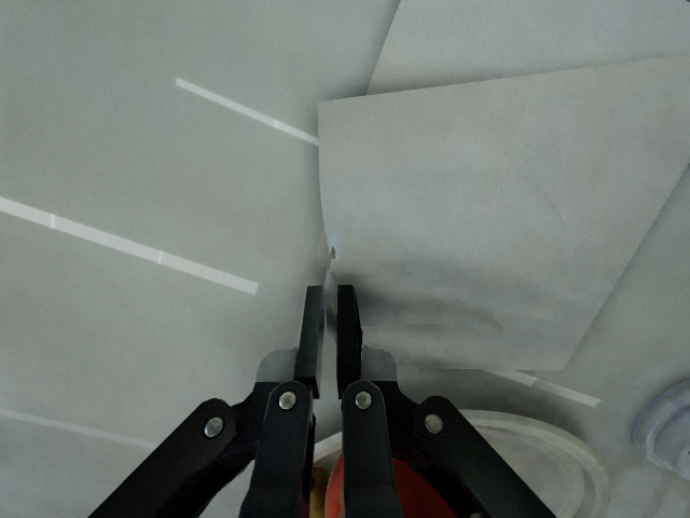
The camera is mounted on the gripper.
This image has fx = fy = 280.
The spot at pixel [214, 210] lies at roughly 11.8 centimeters from the camera.
The z-distance from the camera to the spot at pixel [88, 39] is 9.3 centimeters.
The spot at pixel [661, 209] is at a depth of 11.8 centimeters.
The vector from the spot at pixel [214, 210] to the spot at pixel [541, 158] has a length of 13.3 centimeters.
From where the picture was taken, the spot at pixel [686, 160] is about 10.6 centimeters away.
Seen from the camera, the spot at pixel [541, 158] lies at a depth of 10.5 centimeters.
